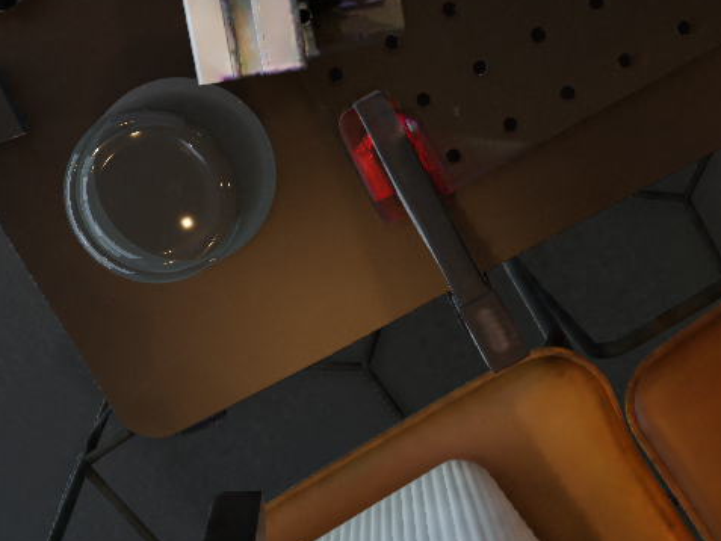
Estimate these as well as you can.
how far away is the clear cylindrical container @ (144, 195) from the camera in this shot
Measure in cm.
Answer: The camera is 36.7 cm from the clear cylindrical container @ (144, 195).
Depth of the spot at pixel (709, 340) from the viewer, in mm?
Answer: That's 560 mm.
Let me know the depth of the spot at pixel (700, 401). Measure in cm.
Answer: 55.1 cm.
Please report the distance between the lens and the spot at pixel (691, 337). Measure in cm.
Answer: I'd say 56.4 cm.
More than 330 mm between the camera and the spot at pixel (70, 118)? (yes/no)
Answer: yes
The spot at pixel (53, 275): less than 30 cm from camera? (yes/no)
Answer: no
